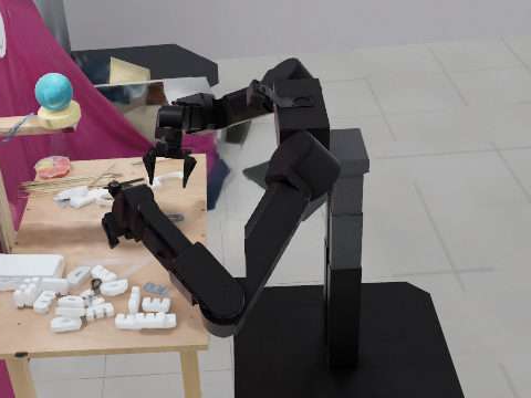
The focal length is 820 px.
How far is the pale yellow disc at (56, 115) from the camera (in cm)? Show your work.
Real size ~ 10.2 cm
Edges: (38, 120), (80, 110)
Size in the image = sqrt((80 - 38)**2 + (120 - 110)**2) = 43 px
Distance = focal length * real size / size in the image = 820 * 10.2 / 43 = 194.5 cm
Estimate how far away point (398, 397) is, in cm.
216.9
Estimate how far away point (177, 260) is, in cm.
163.8
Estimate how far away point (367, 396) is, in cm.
218.1
